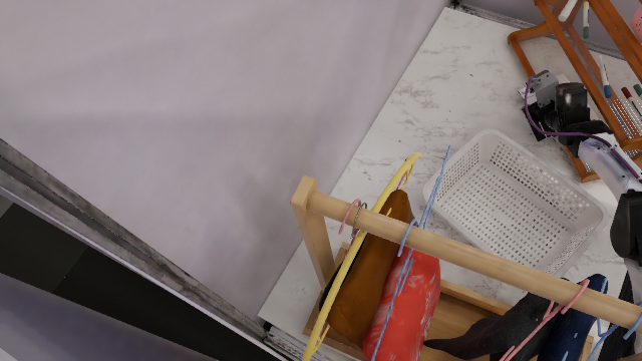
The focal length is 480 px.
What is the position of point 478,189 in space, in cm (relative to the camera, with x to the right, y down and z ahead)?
(40.6, 2.2, 123.7)

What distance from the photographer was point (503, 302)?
1056mm

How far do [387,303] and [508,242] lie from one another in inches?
19.83

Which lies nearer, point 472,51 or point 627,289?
point 627,289

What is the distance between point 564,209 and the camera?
118.9 cm

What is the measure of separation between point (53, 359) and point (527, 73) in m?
1.365

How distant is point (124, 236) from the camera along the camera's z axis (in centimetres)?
55.0

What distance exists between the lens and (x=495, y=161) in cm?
124.0

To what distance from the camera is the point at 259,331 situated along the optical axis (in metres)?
1.139

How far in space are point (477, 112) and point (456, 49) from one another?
0.235 meters

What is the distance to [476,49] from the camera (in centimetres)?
144.5

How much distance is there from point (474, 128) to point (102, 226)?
105.3cm

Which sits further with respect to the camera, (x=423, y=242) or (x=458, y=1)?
(x=458, y=1)

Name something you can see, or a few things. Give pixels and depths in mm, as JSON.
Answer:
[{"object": "pink hanger", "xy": [537, 329], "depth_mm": 630}, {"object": "white plastic basket", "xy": [595, 220], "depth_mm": 1084}, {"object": "wooden clothes rack", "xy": [533, 280], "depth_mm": 563}, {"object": "blue hanger", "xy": [592, 354], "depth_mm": 610}, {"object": "yellow hanger", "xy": [337, 283], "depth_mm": 679}]

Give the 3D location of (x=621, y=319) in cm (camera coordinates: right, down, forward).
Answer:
(33.5, 15.5, 53.6)

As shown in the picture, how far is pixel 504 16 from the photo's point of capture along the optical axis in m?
1.525

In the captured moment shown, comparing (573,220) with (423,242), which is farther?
(573,220)

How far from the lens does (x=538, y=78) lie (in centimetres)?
115.3
